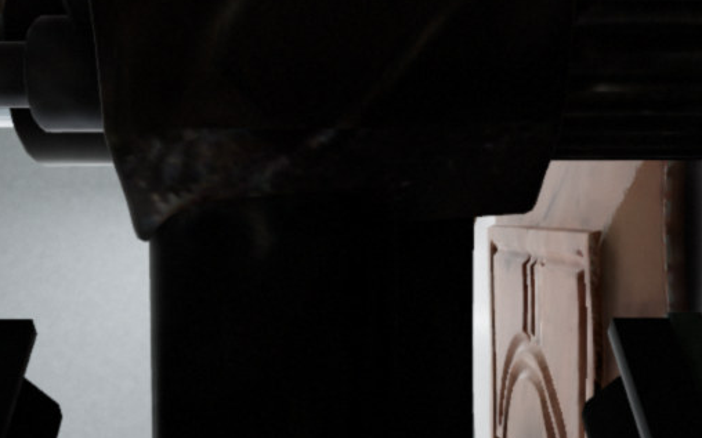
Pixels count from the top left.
**Question:** What's the camera's distance to the spot at pixel (482, 91) in cm?
**Answer:** 9.2

**Question:** Give me the direct distance from the spot at pixel (482, 91) to the spot at pixel (670, 33). Report lengths in cm.
**Answer:** 2.1

**Question:** At what distance from the camera does the spot at pixel (332, 359) appear in cm?
**Answer:** 10.1

**Question:** distance from camera to the spot at pixel (54, 78) in cm?
**Answer:** 10.1

**Question:** Quick sanity check: the spot at pixel (326, 366) more than 20 cm out from the camera? Return a boolean.
**Answer:** false

**Question:** I need to know if the spot at pixel (670, 33) is closer than 20 cm to the camera. Return a boolean.
**Answer:** true

**Question:** How much distance lies between the spot at pixel (326, 366) and the spot at pixel (332, 359), point to point in cm?
**Answer:** 0.1

**Question:** Camera distance of the spot at pixel (202, 21) in cm?
**Answer:** 8.6

